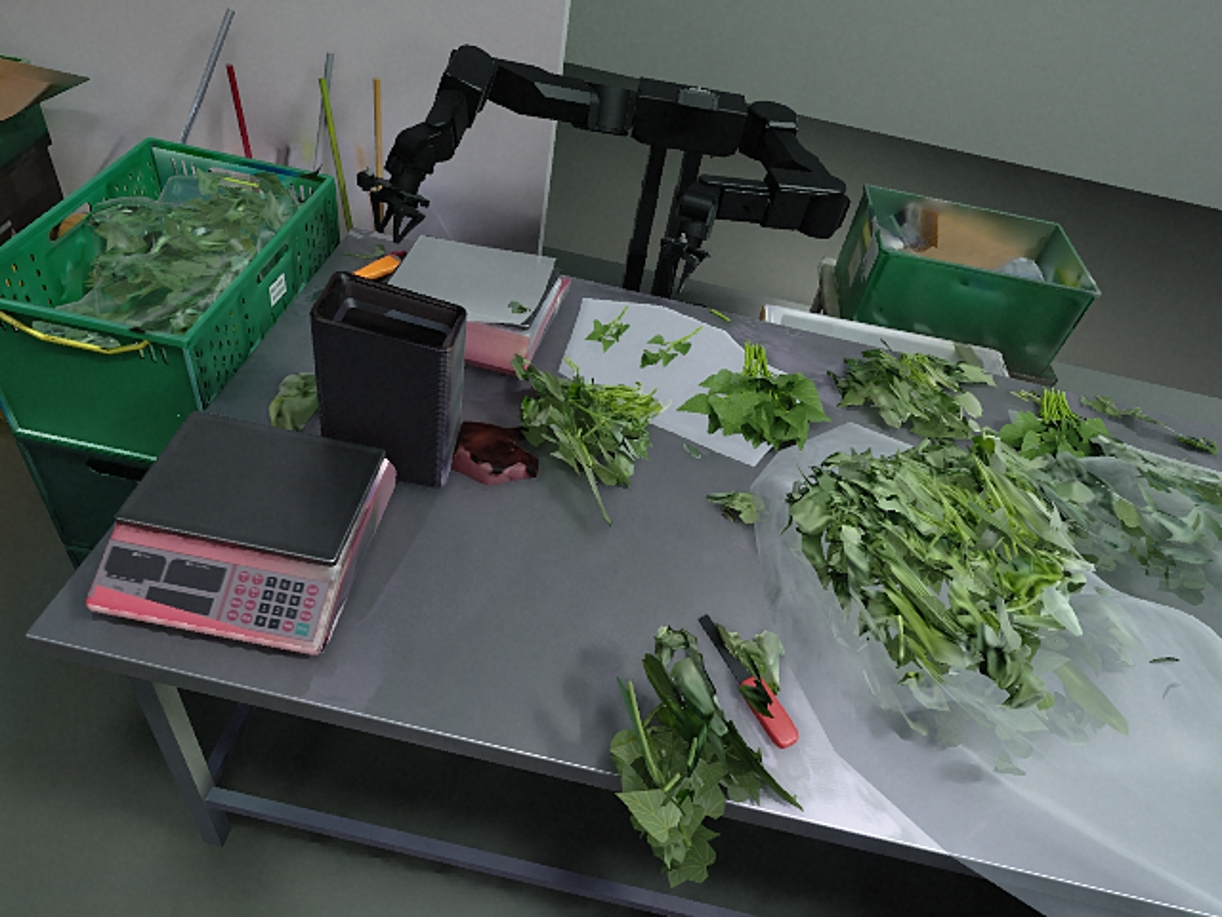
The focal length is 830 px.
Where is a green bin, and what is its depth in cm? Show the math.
Pixel: (948, 302)
Opposite edges: (844, 240), (1086, 310)
Span in the image = sqrt((1086 - 844)^2 + (310 - 240)^2) = 252 px
Real span ≈ 69.5 cm
Distance = focal length * real span / span in the image = 830 * 69.5 / 252 = 228.9 cm
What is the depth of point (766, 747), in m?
1.11
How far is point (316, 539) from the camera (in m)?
1.10
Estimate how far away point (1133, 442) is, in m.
1.73
